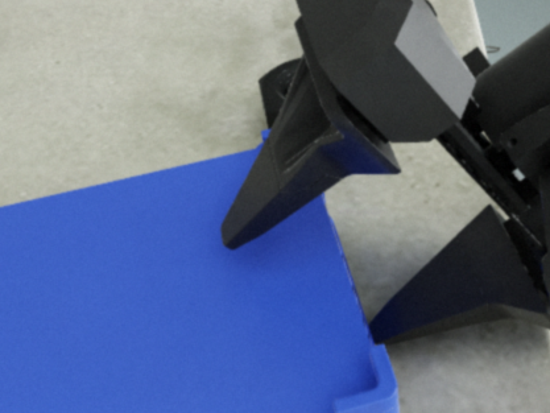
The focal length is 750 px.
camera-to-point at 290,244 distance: 0.27 meters
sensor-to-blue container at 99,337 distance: 0.26 meters
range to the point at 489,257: 0.30 meters
